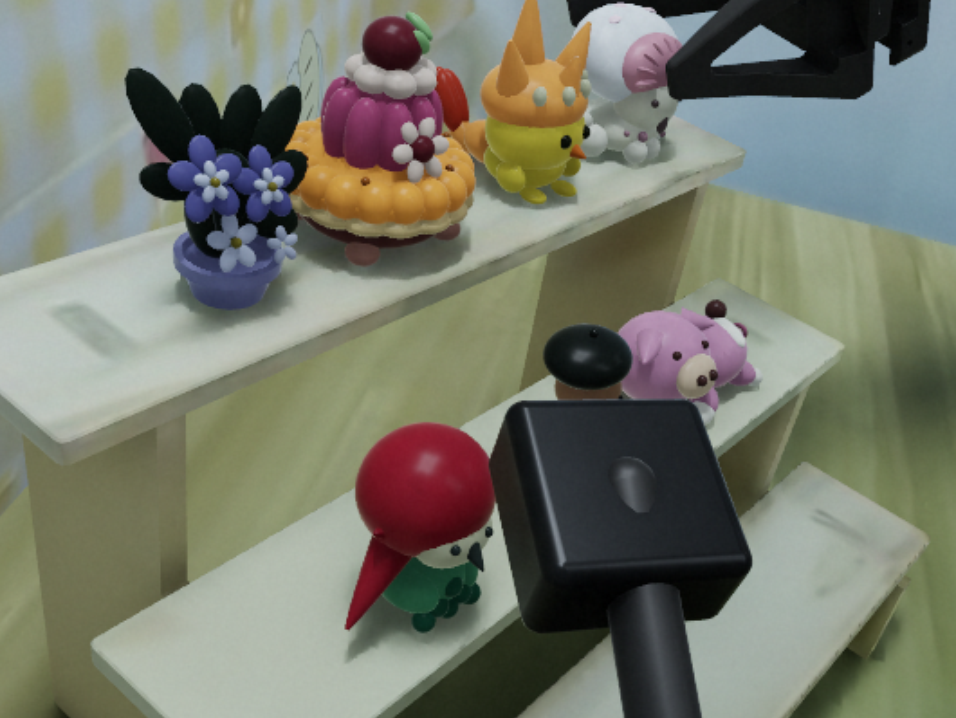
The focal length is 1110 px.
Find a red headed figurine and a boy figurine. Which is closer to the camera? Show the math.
Red headed figurine: pixel (419, 464), depth ≈ 26.4 cm
Boy figurine: pixel (597, 372), depth ≈ 31.0 cm
Depths: 26.4 < 31.0
Answer: red headed figurine
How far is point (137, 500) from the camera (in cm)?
27.7
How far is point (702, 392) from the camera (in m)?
0.369
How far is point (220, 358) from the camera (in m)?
0.268
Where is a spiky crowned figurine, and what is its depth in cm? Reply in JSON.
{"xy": [543, 100], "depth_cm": 34.4}
